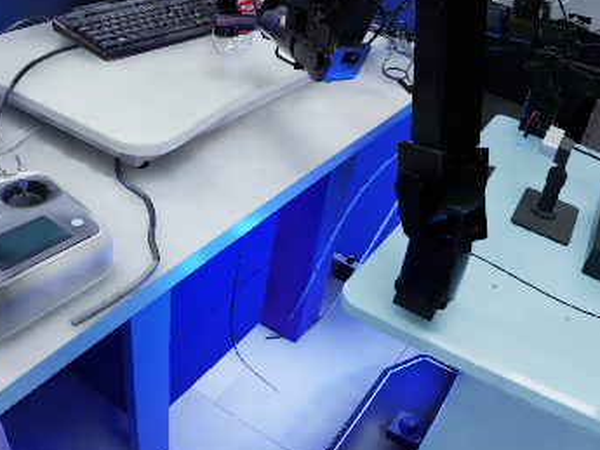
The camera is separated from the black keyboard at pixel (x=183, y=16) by 95.7 cm.
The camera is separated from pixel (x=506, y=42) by 194.0 cm.
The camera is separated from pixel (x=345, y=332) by 156.4 cm.
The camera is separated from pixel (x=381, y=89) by 104.9 cm.
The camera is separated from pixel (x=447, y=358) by 55.0 cm.
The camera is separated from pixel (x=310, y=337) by 152.8 cm.
